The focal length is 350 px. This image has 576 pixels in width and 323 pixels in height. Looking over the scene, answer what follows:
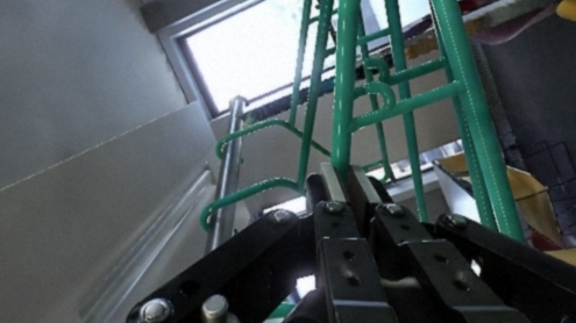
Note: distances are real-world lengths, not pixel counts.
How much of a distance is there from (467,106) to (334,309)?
114 mm

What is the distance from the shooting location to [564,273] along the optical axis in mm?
100

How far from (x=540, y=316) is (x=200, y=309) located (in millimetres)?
86

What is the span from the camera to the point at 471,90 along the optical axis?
0.478 ft

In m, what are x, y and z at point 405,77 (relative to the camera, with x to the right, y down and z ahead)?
(0.057, -0.045, 0.173)

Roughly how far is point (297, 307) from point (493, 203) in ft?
0.398

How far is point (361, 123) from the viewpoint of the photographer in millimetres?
152

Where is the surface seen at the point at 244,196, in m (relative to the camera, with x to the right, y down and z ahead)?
(-0.045, 0.028, 0.354)

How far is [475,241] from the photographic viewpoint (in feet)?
0.366

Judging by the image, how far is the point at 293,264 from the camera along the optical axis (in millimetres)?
118

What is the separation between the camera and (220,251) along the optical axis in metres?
0.100

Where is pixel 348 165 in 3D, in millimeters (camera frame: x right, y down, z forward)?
(25, -1, 159)

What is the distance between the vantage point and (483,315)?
0.250ft

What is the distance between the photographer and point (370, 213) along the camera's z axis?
13.3 centimetres

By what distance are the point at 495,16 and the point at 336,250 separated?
0.534 meters

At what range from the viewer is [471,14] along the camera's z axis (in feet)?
1.626
